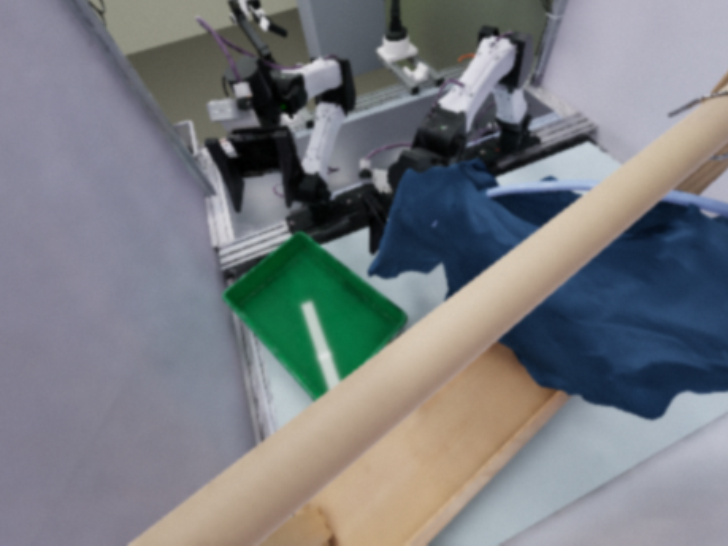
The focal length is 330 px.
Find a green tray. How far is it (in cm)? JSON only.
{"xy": [300, 283], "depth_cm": 82.9}
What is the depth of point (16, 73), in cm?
42.0
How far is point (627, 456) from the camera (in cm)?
57.0
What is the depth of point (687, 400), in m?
0.607
